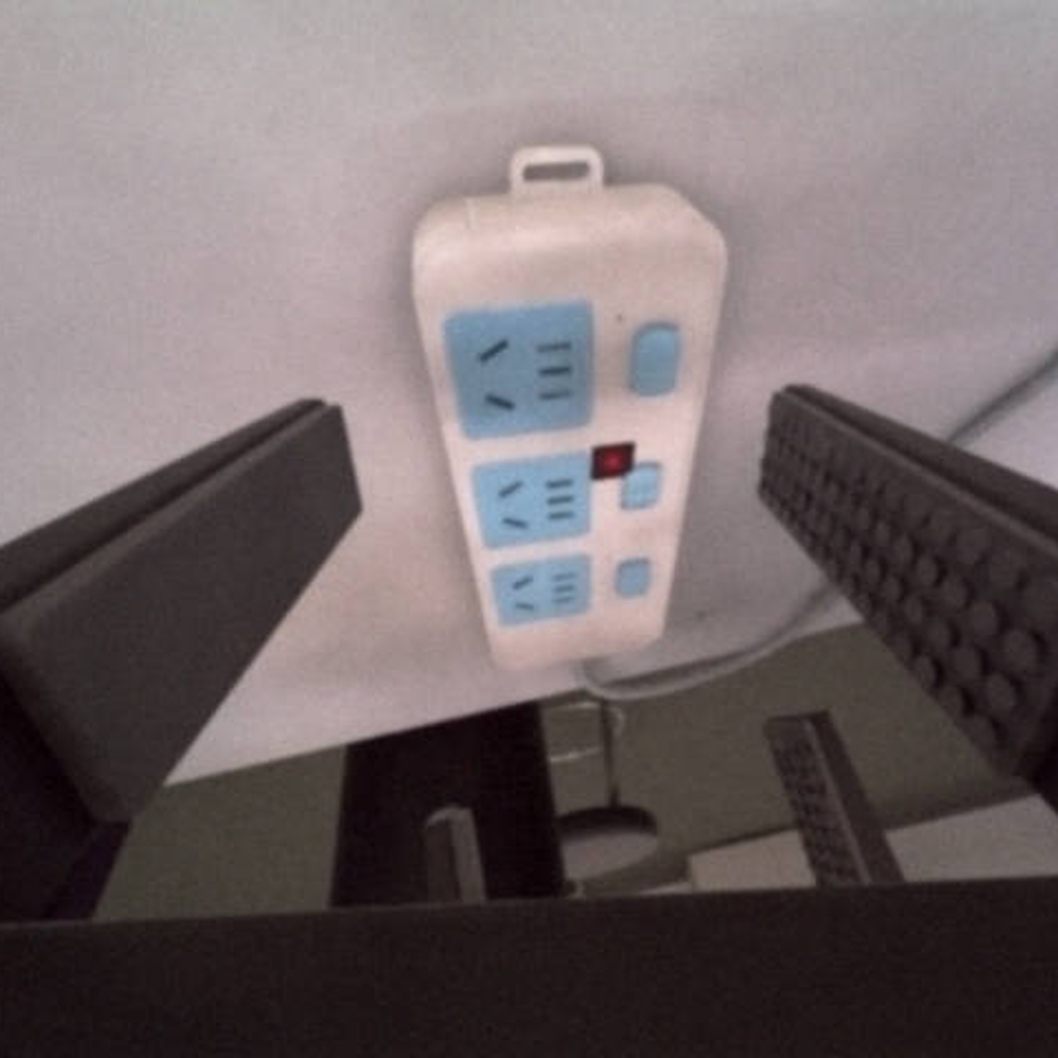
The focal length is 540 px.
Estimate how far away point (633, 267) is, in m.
0.118
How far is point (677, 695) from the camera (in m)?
1.751
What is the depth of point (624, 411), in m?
0.143
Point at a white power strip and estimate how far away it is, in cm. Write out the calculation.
Position in the image: (563, 413)
Edges: (443, 430), (709, 371)
Apparent size = √((709 − 443)² + (430 − 371)²) = 272 px
True size ≈ 7.0 cm
Distance from the camera = focal length × true size ÷ apparent size = 540 × 7.0 ÷ 272 = 13.9 cm
